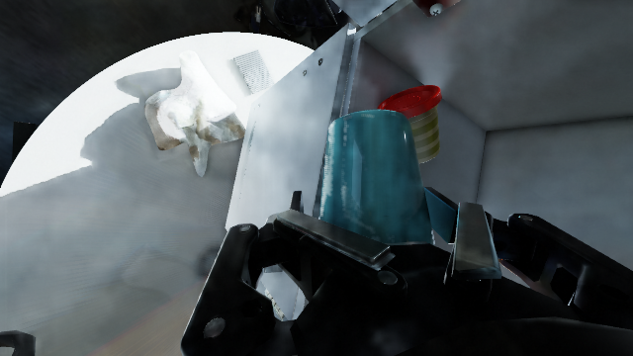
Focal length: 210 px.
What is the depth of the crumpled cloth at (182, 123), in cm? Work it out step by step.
Actual span ≈ 16.4 cm
Endpoints: (158, 147), (219, 87)
Apparent span = √((219 − 158)² + (147 − 87)²) = 86 px
Distance = focal length × actual span ÷ apparent span = 210 × 16.4 ÷ 86 = 40.0 cm
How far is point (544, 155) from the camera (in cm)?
27.0
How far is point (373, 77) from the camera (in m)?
0.191
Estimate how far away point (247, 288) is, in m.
0.068
